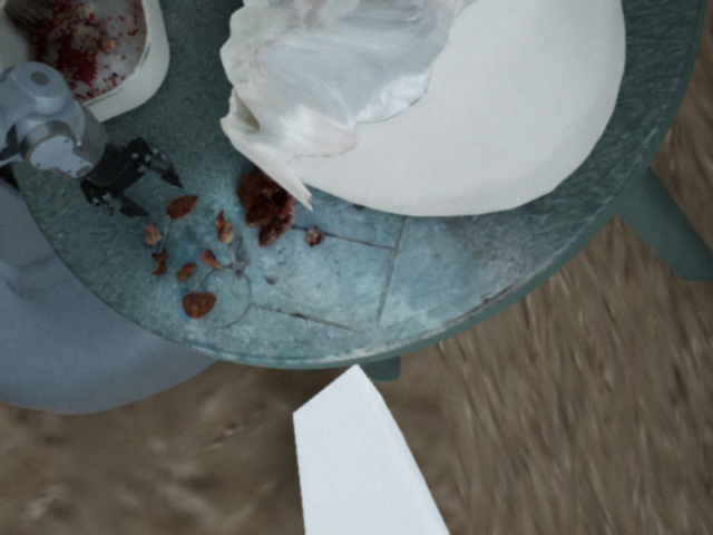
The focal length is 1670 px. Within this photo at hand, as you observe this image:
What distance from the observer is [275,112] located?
168.6 centimetres

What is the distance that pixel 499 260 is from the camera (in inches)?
73.26

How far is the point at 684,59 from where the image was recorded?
72.44 inches

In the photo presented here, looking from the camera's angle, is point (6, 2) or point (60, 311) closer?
point (6, 2)

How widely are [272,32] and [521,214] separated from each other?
1.145 ft

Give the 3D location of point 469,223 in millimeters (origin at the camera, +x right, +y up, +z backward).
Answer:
(128, 50, -1885)

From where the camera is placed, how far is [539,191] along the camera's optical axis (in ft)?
5.87

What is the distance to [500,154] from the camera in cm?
168.4

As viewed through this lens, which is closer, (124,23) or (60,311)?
(124,23)

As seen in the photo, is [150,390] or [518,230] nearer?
[518,230]

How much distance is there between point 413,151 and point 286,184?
147 millimetres

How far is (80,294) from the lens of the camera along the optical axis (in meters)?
2.65

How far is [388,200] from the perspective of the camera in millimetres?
1713

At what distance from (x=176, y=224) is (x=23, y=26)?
0.35m

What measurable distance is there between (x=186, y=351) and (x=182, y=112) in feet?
2.22

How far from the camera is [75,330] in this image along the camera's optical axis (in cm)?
263.7

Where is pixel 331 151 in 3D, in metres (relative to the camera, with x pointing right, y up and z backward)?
(-0.025, 0.116, -1.663)
